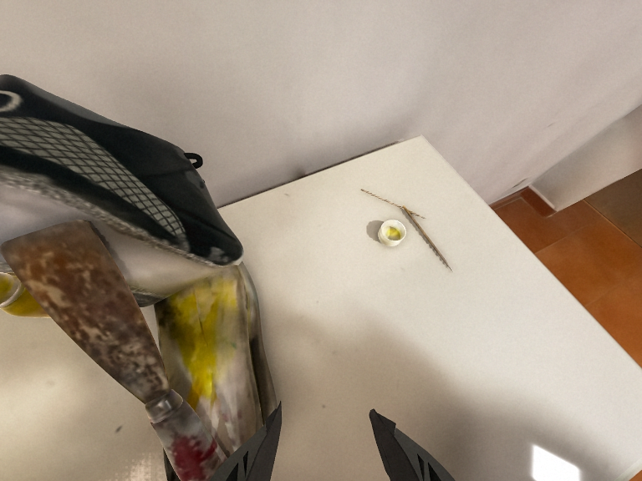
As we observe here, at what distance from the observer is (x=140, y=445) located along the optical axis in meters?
0.190

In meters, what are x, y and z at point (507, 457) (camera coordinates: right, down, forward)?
(0.166, 0.193, 0.184)

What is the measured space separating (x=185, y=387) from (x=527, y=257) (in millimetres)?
406

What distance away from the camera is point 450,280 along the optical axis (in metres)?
0.250

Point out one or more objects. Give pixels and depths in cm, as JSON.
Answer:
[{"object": "white bottle cap", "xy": [387, 234], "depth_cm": 27.4}, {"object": "rusty putty knife", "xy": [58, 261], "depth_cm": 10.7}]

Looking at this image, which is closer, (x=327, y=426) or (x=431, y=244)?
(x=327, y=426)

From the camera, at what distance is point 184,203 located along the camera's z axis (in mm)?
162

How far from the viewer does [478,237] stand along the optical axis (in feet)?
0.897

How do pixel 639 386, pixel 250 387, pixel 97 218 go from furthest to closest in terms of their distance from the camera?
pixel 639 386 > pixel 250 387 > pixel 97 218

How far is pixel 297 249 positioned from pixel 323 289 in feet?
0.203

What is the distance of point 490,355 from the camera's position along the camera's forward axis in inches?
8.55

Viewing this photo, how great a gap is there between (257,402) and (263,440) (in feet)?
0.376

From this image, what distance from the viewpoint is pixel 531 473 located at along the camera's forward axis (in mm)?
180

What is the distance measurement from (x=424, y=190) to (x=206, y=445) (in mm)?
352

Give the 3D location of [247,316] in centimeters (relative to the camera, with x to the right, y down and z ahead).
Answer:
(-7.3, 7.6, 20.6)

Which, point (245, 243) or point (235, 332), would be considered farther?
point (245, 243)

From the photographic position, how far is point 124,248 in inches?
5.36

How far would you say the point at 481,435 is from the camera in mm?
191
